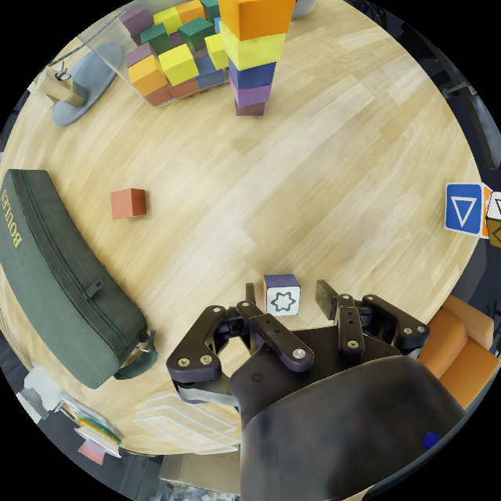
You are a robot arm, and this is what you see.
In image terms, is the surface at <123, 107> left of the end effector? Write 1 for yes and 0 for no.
1

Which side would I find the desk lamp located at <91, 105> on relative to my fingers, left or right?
left

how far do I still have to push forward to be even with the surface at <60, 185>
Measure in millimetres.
16

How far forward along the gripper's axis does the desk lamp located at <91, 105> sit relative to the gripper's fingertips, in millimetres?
12

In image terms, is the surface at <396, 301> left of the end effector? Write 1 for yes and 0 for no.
0

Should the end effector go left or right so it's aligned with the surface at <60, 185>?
left

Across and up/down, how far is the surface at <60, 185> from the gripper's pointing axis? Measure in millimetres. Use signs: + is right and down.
-287, -123

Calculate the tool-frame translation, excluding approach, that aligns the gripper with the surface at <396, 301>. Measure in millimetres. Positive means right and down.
163, 37

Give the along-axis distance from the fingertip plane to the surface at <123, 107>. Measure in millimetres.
16

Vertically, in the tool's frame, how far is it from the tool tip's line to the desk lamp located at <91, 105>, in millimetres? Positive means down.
-223

